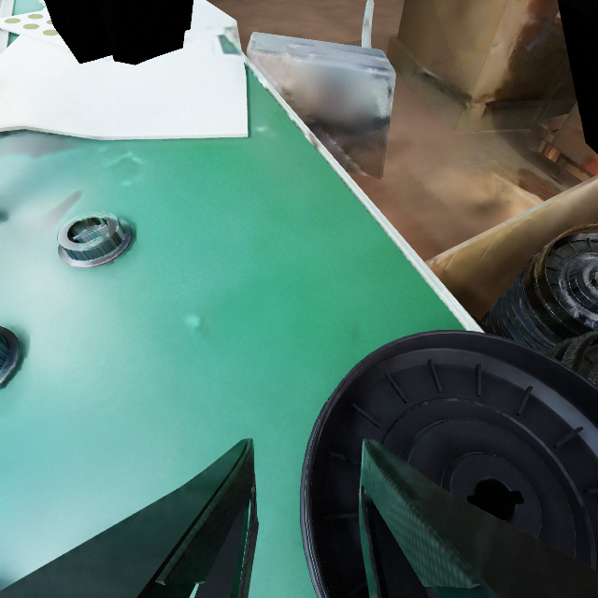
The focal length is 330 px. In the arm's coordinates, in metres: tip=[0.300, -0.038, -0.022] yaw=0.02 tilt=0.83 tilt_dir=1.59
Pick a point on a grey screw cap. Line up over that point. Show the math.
Grey screw cap: pixel (103, 242)
Where the gripper would land: (304, 480)
Gap right in the picture ~ -0.157 m
Gap up in the picture ~ 0.171 m
Picture right, in the arm's axes = (cos(yaw), sin(yaw)) = (cos(0.02), sin(0.02)) = (1.000, 0.020)
Picture up, in the arm's axes = (-sin(yaw), cos(yaw)) = (-0.020, 1.000)
Move = gap right * picture right + gap up * picture up = -0.157 * (1.000, 0.020) + 0.171 * (-0.020, 1.000) = (-0.160, 0.168) m
Goal = tip + move = (0.300, -0.038) + (-0.160, 0.168) = (0.140, 0.130) m
Distance to move = sqrt((-0.160)**2 + 0.168**2) = 0.232 m
Lined up before moving (within 0.02 m)? 0.232 >= 0.02, so no
